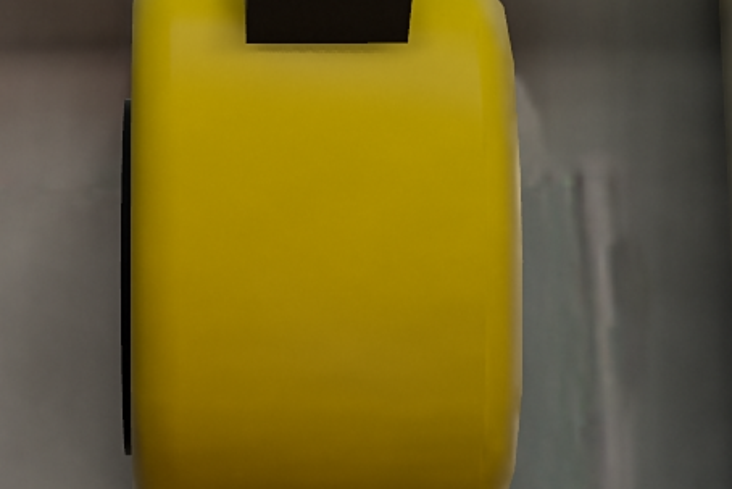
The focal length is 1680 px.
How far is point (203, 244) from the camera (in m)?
0.133
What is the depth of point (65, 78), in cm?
19.3
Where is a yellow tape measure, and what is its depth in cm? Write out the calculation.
Pixel: (249, 275)
Edges: (120, 252), (522, 252)
Span in the image = 522 - 120 = 402 px
Actual span ~ 3.3 cm
Depth = focal length * actual span / span in the image = 1680 * 3.3 / 402 = 13.8 cm
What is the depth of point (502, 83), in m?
0.139
